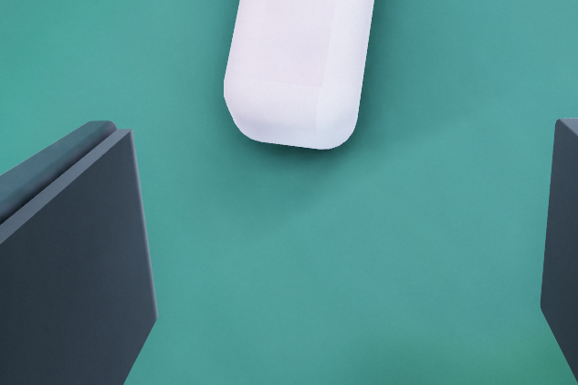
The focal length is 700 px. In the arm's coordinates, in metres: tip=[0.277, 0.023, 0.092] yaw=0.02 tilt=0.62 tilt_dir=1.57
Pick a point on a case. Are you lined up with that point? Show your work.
Case: pixel (330, 6)
Going straight down, the gripper lands at: (350, 288)
Gap right in the image ~ -0.003 m
Gap up in the image ~ 0.059 m
Image right, in the arm's axes = (cos(yaw), sin(yaw)) = (cos(0.02), sin(0.02)) = (1.000, 0.020)
Image up, in the arm's axes = (-sin(yaw), cos(yaw)) = (-0.020, 1.000)
Move = gap right * image right + gap up * image up = -0.003 * (1.000, 0.020) + 0.059 * (-0.020, 1.000) = (-0.004, 0.059) m
New position = tip + move = (0.277, 0.023) + (-0.004, 0.059) = (0.273, 0.082) m
Distance to move = sqrt((-0.004)**2 + 0.059**2) = 0.059 m
Lined up (within 0.02 m)? 0.059 >= 0.02, so no
